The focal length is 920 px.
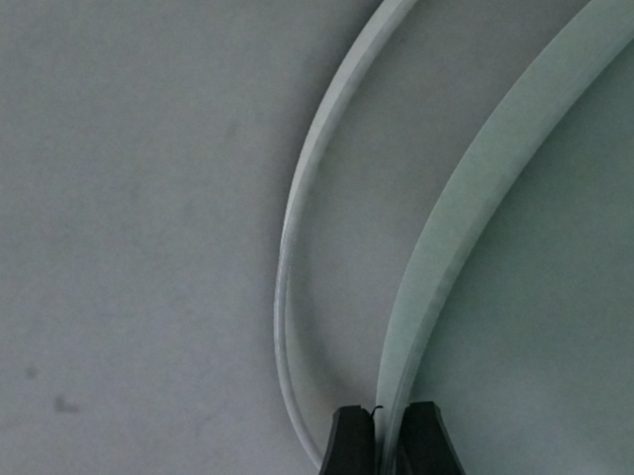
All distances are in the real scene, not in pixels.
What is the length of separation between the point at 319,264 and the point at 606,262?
61 millimetres

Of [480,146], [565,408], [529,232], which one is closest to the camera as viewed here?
[480,146]

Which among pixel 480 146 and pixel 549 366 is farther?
pixel 549 366

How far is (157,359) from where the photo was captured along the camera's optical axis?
0.647ft

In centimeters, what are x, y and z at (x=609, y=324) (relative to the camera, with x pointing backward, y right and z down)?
(-16.9, 5.4, 1.6)

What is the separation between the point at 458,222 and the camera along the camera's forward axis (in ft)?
0.41

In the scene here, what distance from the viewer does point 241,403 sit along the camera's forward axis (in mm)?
213

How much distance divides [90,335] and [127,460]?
37mm

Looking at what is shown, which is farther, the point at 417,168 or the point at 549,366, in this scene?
the point at 417,168

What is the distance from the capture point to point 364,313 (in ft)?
0.68

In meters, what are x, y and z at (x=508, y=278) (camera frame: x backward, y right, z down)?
(-0.153, 0.032, 0.007)

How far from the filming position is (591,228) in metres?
0.15

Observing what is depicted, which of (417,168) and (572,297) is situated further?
(417,168)

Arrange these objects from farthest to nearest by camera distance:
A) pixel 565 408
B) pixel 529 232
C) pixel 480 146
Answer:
pixel 565 408, pixel 529 232, pixel 480 146

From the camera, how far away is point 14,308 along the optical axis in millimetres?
178

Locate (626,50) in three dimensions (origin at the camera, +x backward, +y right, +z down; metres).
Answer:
(-0.138, 0.047, -0.028)

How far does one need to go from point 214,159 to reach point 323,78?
0.085ft

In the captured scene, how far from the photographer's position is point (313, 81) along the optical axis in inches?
6.96

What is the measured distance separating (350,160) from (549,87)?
7.0 centimetres

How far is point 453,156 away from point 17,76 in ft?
0.29

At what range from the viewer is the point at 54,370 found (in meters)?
0.19

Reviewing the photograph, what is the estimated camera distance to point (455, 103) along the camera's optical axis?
0.19 m

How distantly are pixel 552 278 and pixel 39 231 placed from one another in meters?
0.09
